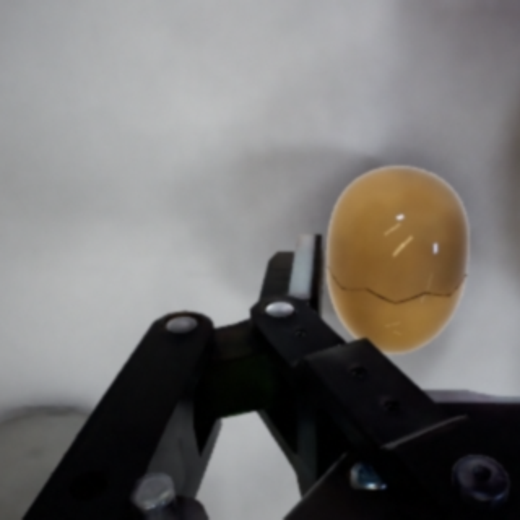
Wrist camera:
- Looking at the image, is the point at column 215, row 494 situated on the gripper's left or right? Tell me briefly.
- Left!
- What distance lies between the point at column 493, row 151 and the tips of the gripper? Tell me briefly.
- 5.1 cm in a straight line.
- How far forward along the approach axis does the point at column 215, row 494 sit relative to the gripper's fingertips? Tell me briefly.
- 3.5 cm forward.
